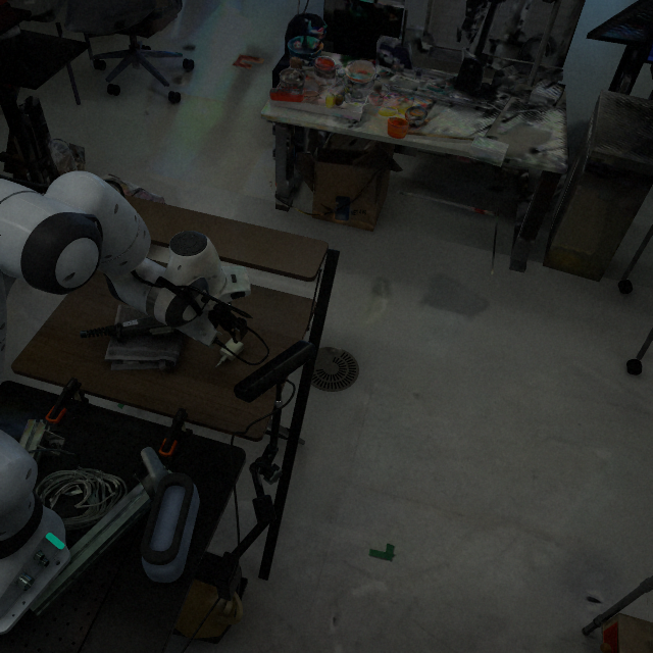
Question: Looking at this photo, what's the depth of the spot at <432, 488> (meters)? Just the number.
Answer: 2.09

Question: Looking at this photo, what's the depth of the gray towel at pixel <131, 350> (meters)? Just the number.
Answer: 1.48

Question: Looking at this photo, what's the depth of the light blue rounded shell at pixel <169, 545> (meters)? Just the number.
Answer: 1.10

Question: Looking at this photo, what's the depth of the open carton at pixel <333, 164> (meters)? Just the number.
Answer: 2.73

